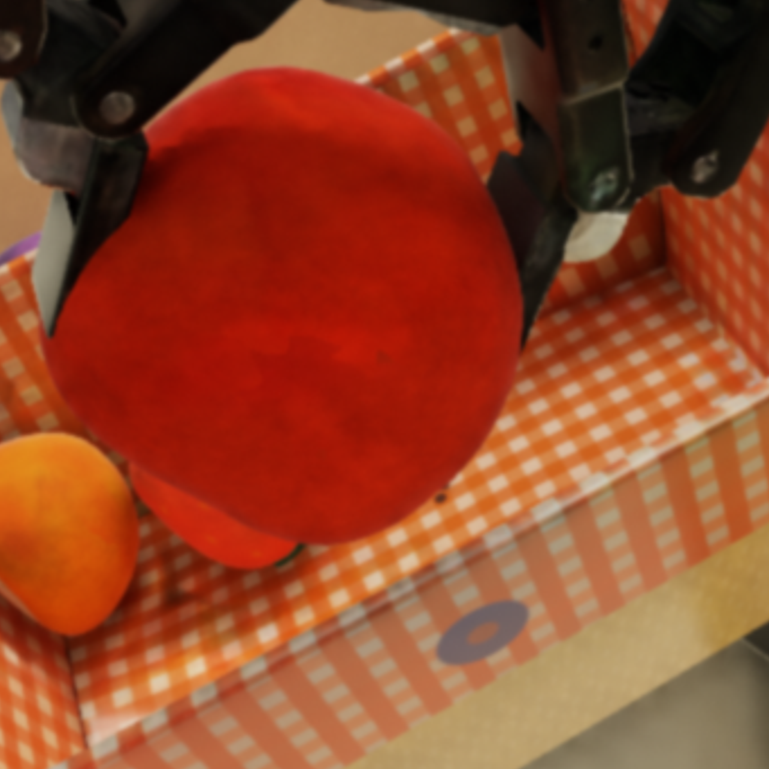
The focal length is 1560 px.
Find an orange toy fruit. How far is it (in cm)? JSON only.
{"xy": [50, 562], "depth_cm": 40.8}
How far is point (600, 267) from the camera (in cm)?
47.9
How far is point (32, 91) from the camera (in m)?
0.23
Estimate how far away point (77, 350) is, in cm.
24.1
